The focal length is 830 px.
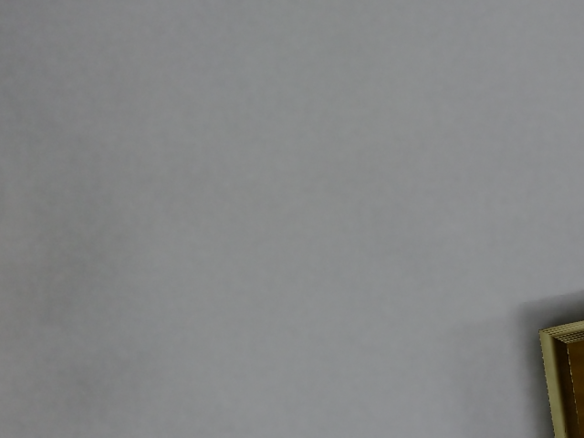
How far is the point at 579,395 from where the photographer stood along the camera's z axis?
278mm

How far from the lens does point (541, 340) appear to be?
11.70 inches

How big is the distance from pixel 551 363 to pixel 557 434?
2.8 cm

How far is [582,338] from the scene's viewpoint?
0.278m

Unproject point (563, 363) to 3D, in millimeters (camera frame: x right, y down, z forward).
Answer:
(92, 49, 282)

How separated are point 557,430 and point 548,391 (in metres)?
0.014

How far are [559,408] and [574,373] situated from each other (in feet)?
0.070

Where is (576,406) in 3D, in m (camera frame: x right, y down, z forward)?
(0.095, 0.063, 0.278)

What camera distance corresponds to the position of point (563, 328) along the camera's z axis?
0.294 meters

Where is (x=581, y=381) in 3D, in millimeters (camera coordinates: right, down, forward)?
(97, 54, 277)

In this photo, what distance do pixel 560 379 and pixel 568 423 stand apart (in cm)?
1.6

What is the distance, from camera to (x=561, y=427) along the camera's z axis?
294 mm

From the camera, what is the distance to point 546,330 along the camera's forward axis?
11.62 inches

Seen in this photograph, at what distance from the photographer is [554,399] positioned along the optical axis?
0.969ft

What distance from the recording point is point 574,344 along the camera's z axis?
276 millimetres

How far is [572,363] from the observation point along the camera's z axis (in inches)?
10.89

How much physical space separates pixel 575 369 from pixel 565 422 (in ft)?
0.081
